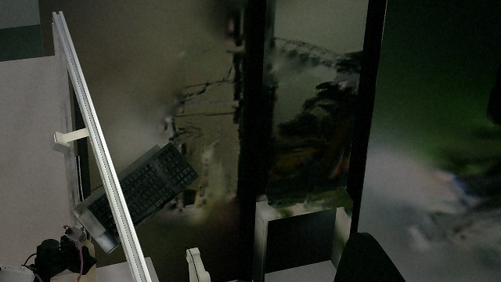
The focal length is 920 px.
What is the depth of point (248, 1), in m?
3.54
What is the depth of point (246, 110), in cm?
379.3
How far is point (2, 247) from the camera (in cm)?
307.3
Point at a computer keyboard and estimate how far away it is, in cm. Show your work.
Pixel: (160, 178)
Opposite edges: (137, 166), (167, 203)
Span in pixels = sqrt((167 - 137)**2 + (203 - 166)**2) = 48 px
Real span ~ 15.7 cm
Distance = focal length * real span / span in pixels = 920 * 15.7 / 48 = 300.9 cm
